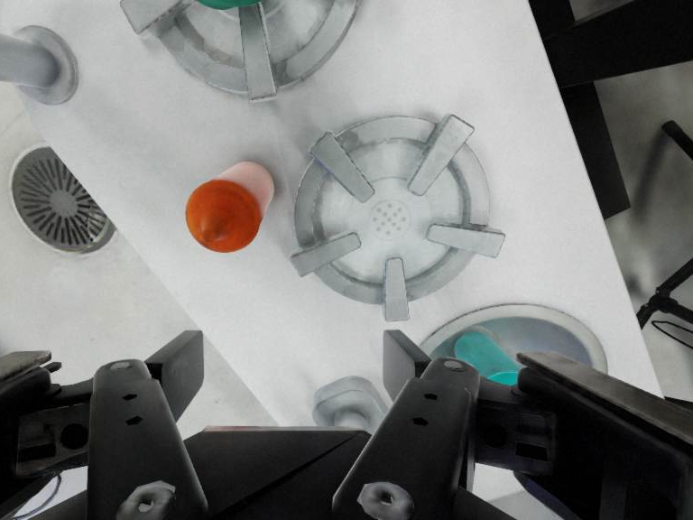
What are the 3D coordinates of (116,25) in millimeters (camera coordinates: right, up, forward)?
(-142, 144, 190)

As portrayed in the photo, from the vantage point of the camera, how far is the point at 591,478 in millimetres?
79

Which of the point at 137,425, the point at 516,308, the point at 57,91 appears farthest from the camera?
the point at 516,308

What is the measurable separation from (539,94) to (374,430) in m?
0.28

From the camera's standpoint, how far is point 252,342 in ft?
0.91

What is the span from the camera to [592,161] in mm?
655

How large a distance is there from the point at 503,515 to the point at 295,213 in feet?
0.66

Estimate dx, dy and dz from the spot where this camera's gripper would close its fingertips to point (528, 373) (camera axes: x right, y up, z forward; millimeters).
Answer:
(65, 10, -52)

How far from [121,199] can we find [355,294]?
0.612 ft

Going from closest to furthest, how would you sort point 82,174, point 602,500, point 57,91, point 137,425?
point 137,425 < point 602,500 < point 57,91 < point 82,174

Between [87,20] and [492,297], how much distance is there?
0.33 m

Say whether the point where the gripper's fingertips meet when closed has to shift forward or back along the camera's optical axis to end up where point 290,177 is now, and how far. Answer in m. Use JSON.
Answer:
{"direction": "forward", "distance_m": 0.093}

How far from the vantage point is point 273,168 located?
227 mm

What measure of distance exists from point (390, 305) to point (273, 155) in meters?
0.13

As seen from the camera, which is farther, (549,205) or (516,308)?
(516,308)

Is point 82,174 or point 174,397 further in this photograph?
point 82,174

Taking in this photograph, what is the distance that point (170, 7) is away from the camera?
170mm

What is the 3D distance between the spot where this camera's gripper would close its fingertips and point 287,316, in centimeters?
13.5

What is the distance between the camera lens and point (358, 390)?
28.0 centimetres

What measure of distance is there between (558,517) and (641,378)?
0.30 meters

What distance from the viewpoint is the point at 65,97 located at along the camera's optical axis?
0.651 feet

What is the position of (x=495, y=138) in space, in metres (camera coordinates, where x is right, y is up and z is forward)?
(0.093, 0.078, 0.231)

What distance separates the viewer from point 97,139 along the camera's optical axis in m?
0.21

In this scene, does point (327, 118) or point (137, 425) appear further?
point (327, 118)

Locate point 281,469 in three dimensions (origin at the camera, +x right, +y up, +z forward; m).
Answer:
(-0.010, -0.032, 0.050)

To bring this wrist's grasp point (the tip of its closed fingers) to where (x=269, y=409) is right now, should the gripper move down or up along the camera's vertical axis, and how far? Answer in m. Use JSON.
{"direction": "down", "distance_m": 0.101}

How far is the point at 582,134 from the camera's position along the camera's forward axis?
638mm
